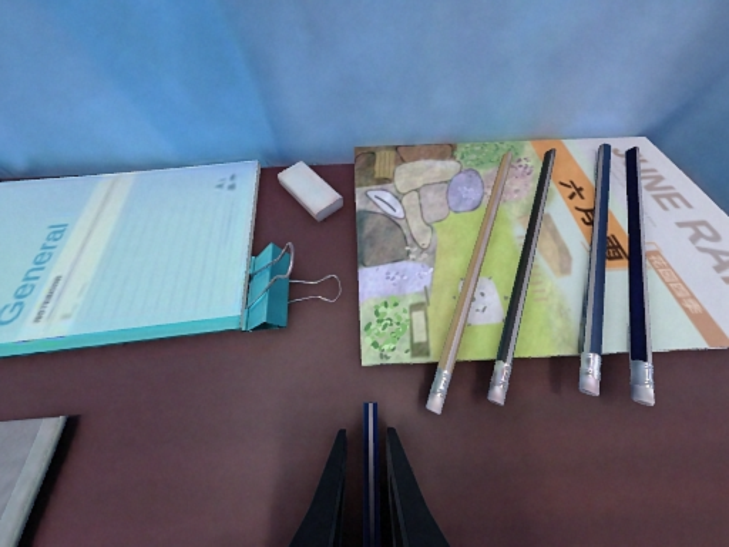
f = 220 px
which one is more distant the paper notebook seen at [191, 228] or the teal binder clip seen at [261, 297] the paper notebook
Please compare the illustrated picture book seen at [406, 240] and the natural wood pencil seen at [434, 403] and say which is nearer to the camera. the natural wood pencil
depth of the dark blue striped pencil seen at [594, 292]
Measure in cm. 12.1 centimetres
